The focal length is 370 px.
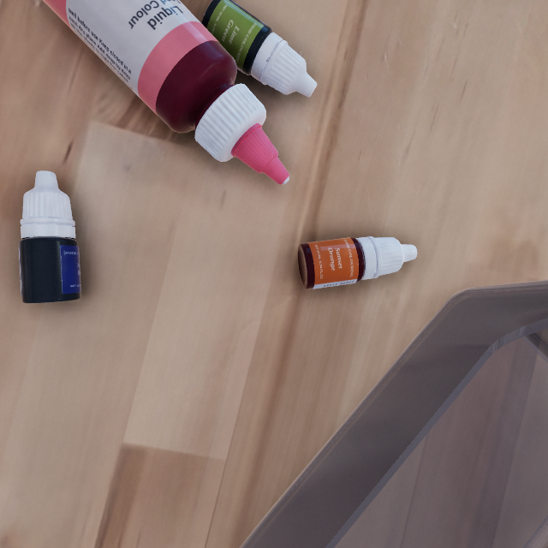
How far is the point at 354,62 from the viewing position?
0.165m

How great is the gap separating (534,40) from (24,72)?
0.750 ft

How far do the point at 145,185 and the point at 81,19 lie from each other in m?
0.059

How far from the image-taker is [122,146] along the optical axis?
153 mm

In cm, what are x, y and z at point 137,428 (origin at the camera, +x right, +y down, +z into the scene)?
(-5.8, 6.5, 15.5)

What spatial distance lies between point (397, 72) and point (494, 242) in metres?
0.091

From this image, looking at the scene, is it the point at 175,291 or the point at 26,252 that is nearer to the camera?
the point at 26,252

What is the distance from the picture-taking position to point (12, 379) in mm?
149

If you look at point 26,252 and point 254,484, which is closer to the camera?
point 26,252

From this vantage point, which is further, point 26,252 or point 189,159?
point 189,159

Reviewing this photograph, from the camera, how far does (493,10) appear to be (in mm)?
172

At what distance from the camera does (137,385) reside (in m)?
0.155

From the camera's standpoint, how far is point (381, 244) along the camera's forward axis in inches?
5.87

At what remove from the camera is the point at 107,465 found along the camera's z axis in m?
0.153

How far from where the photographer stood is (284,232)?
161 millimetres

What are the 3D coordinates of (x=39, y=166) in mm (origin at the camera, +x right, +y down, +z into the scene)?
(-95, -44, 150)

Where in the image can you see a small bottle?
[46,283]

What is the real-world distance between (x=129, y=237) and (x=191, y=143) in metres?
0.048
